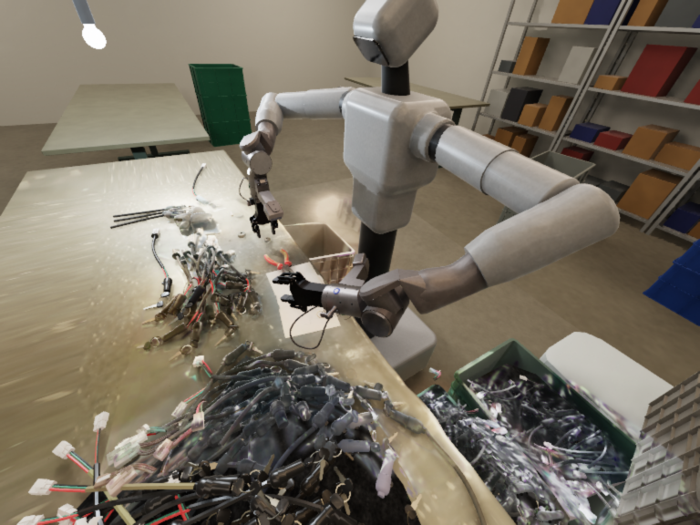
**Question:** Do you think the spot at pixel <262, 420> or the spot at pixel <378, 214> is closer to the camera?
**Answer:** the spot at pixel <262, 420>

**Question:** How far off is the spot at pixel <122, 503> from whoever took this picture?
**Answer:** 420 mm

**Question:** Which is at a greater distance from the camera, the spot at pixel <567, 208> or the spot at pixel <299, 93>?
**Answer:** the spot at pixel <299, 93>

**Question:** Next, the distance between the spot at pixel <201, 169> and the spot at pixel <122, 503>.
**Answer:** 1405 mm

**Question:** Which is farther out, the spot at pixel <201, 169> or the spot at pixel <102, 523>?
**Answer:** the spot at pixel <201, 169>

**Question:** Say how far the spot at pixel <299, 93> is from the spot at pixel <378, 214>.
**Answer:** 509 mm

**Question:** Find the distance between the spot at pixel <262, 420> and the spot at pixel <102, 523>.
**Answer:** 238 mm

